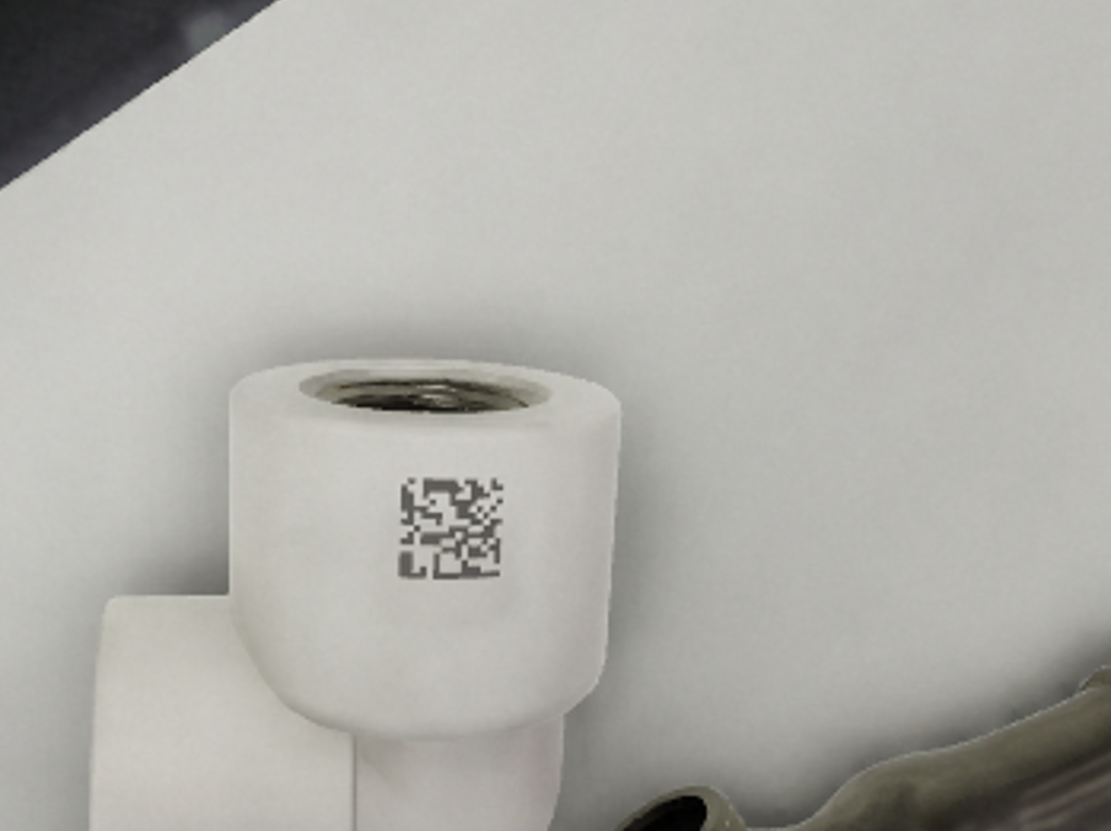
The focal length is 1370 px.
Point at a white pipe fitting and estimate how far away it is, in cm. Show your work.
Pixel: (367, 670)
Edges: (98, 640), (601, 673)
Size in pixels = sqrt((601 - 98)**2 + (673 - 640)**2) = 504 px
Real size ~ 4.6 cm
Depth = focal length * real size / size in pixels = 1370 * 4.6 / 504 = 12.5 cm
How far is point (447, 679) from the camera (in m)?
0.118
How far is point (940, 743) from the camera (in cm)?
16.8
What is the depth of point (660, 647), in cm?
16.1
